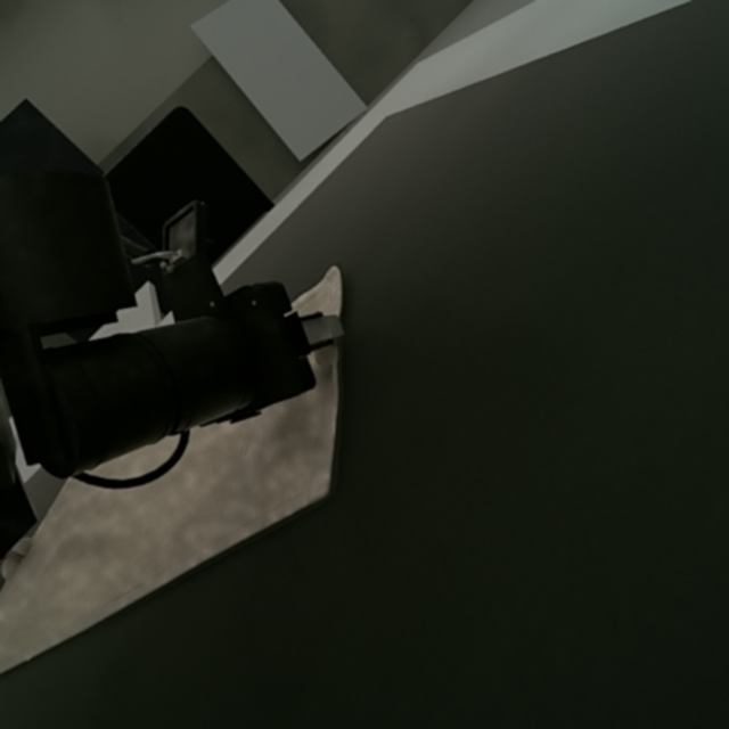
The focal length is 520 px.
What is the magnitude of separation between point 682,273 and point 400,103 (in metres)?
0.874

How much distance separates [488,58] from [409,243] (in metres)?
0.486

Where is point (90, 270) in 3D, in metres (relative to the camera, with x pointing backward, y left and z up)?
(-0.217, 0.114, 0.039)

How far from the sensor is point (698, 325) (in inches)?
7.85

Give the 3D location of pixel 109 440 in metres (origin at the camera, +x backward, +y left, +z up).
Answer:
(-0.225, 0.110, -0.033)

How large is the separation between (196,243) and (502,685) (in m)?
0.253

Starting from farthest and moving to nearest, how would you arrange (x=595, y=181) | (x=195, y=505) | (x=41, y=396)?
1. (x=195, y=505)
2. (x=595, y=181)
3. (x=41, y=396)

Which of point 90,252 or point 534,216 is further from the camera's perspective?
point 534,216

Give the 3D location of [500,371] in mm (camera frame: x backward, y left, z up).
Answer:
(-256, -67, -4)

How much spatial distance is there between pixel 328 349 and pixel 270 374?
0.089 meters

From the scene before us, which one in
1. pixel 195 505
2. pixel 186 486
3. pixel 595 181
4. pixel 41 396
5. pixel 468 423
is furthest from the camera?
pixel 186 486

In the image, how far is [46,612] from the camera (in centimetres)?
40.6

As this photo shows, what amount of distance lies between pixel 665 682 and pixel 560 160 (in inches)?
12.90

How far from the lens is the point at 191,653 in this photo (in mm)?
266

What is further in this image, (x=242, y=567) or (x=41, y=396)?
(x=242, y=567)

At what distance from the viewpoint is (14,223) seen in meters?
0.203

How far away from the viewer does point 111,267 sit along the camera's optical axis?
226mm

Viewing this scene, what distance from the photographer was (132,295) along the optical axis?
0.787ft

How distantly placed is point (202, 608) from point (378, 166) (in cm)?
57.7

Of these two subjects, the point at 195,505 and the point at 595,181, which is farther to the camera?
the point at 195,505

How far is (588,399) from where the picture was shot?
0.210 meters

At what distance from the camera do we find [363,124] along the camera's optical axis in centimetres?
106.9

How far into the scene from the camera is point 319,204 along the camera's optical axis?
0.773 m
